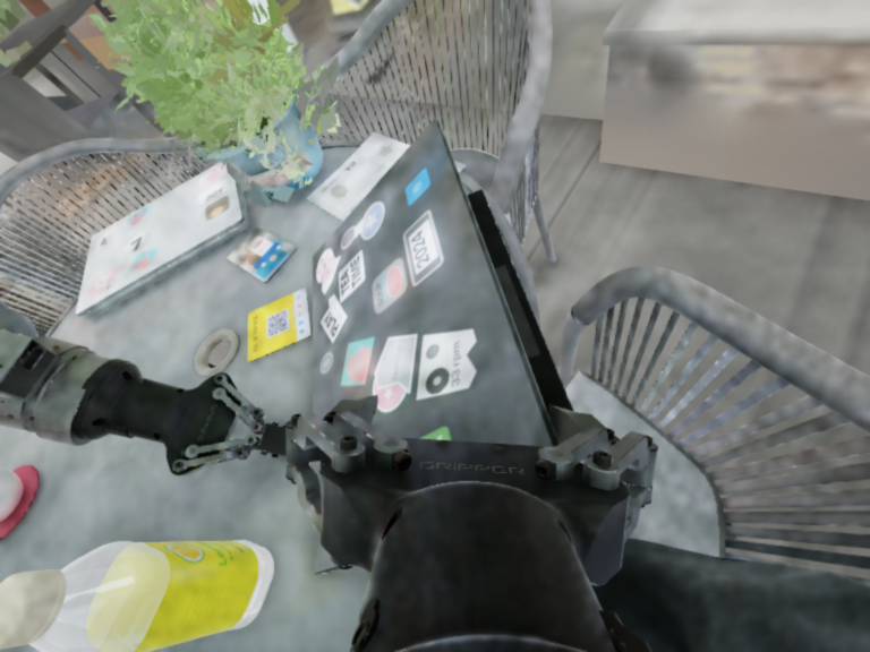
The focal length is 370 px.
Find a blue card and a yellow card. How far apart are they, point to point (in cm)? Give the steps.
Blue card: pixel (273, 251), depth ≈ 55.7 cm
Yellow card: pixel (281, 325), depth ≈ 47.9 cm
Offset in the image plane ≈ 11.9 cm
Depth offset = 55.7 − 47.9 = 7.8 cm
Distance = √(offset in the image plane² + depth offset²) = √(11.9² + 7.8²) = 14.2 cm
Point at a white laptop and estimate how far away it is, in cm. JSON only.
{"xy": [185, 216], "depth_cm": 65.6}
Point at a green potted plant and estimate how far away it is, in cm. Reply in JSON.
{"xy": [194, 48], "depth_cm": 45.4}
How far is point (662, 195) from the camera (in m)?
1.279
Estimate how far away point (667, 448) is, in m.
0.562
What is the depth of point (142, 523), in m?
0.401
